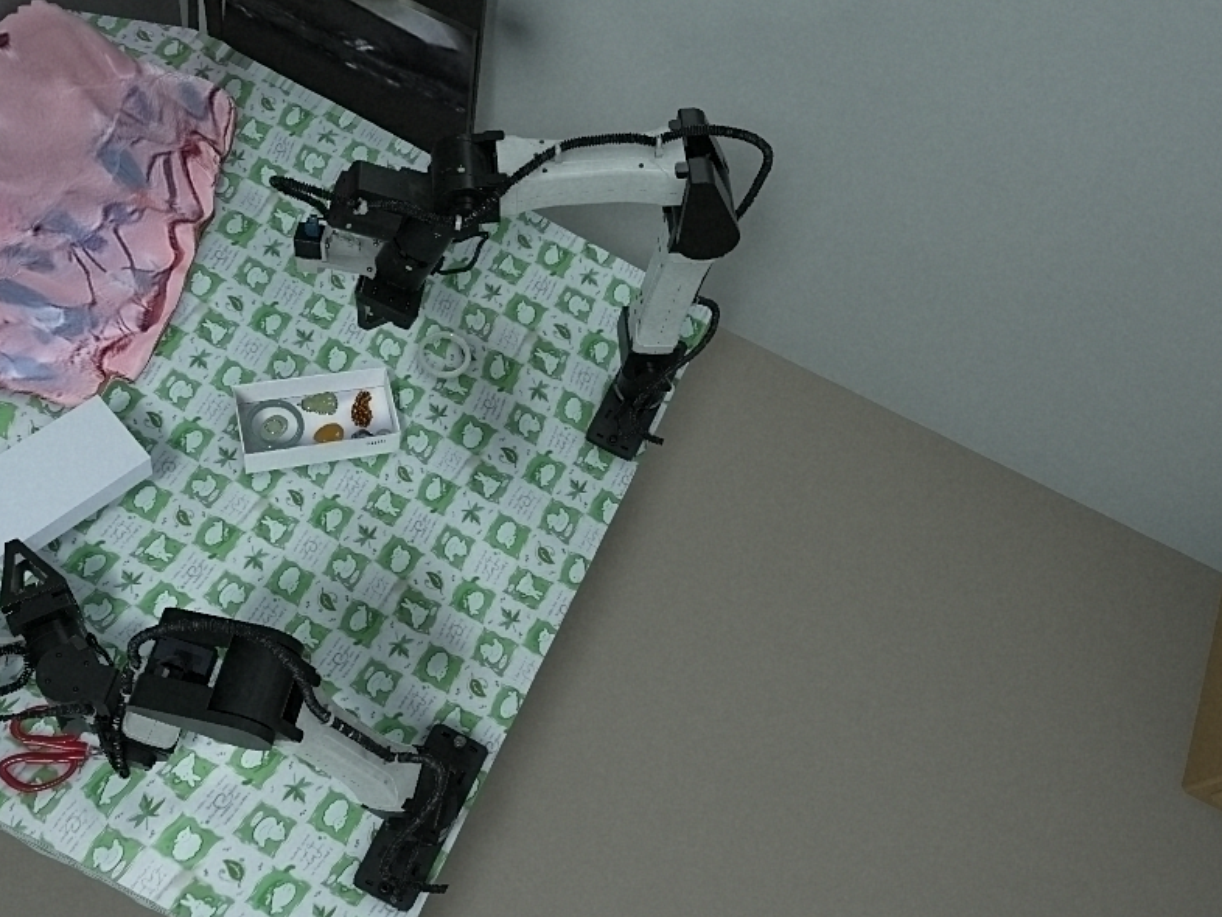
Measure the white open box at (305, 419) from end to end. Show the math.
Real size: about 19.2 cm
Edge pixels: (239, 429), (394, 407)
Size in the image = sqrt((394 - 239)^2 + (429 - 407)^2) = 157 px
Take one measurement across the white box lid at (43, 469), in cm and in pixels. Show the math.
Real size: about 10.3 cm
Edge pixels: (24, 439), (77, 523)
Size in the image = sqrt((77 - 24)^2 + (523 - 439)^2) = 99 px
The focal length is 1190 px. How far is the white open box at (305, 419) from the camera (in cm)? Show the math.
Depth = focal length * real size / size in the image = 1190 * 19.2 / 157 = 145.5 cm
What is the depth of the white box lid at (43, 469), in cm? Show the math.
Depth = focal length * real size / size in the image = 1190 * 10.3 / 99 = 123.8 cm
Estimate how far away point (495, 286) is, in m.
1.605
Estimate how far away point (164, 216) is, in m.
1.543
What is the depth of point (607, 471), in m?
1.517
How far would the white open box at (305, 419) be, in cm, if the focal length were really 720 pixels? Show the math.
Depth = focal length * real size / size in the image = 720 * 19.2 / 157 = 88.1 cm
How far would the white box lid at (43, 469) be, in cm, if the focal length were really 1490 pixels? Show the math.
Depth = focal length * real size / size in the image = 1490 * 10.3 / 99 = 155.0 cm
